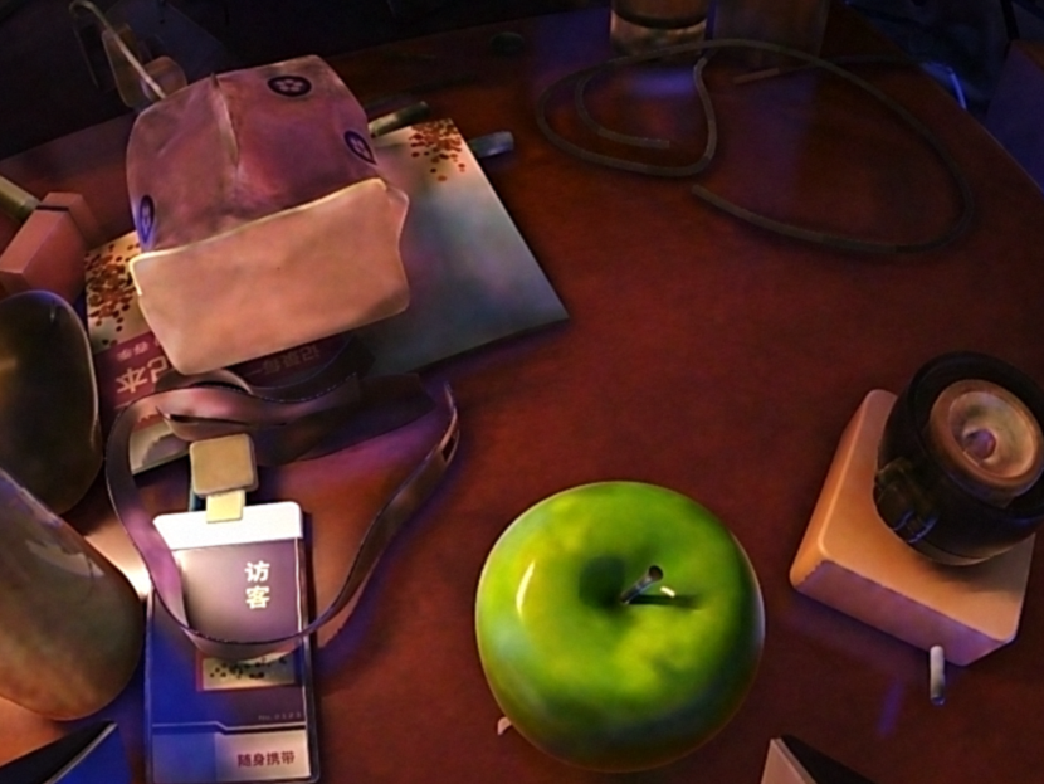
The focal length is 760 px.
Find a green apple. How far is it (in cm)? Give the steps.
Location: (603, 580)
Edges: (479, 654), (762, 598)
Apparent size = sqrt((762 - 479)^2 + (654 - 598)^2) = 288 px
Actual size ≈ 7.4 cm
Distance = focal length * actual size / apparent size = 760 * 7.4 / 288 = 19.5 cm
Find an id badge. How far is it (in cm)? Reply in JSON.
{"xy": [219, 719], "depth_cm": 22.6}
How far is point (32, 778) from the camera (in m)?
0.07
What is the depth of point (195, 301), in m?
0.26
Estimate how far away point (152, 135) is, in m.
0.30
